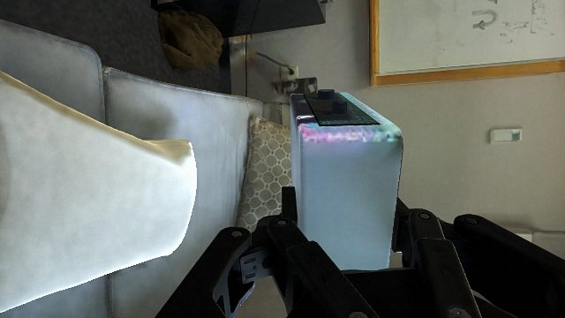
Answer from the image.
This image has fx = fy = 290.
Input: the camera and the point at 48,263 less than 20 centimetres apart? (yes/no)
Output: No.
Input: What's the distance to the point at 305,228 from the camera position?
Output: 13.5 centimetres.
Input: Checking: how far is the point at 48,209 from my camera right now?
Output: 32.5 centimetres.
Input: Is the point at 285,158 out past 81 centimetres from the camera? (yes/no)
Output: Yes.
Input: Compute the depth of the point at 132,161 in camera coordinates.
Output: 45.1 centimetres.
